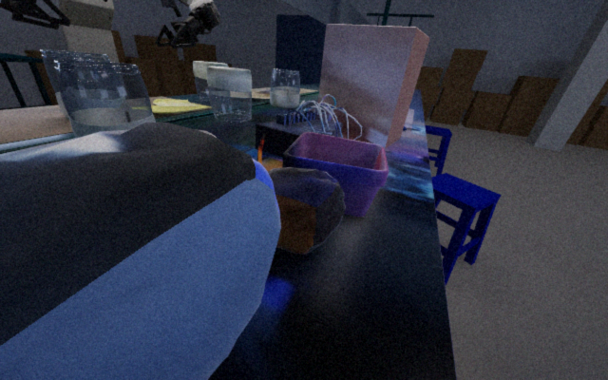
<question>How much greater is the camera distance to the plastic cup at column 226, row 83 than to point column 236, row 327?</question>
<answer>67.7 cm</answer>
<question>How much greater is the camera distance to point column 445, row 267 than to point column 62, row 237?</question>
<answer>110.6 cm</answer>
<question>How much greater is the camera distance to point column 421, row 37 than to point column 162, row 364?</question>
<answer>58.2 cm</answer>
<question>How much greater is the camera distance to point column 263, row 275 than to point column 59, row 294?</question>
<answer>9.2 cm</answer>
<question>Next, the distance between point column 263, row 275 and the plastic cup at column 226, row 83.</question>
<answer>83.1 cm</answer>
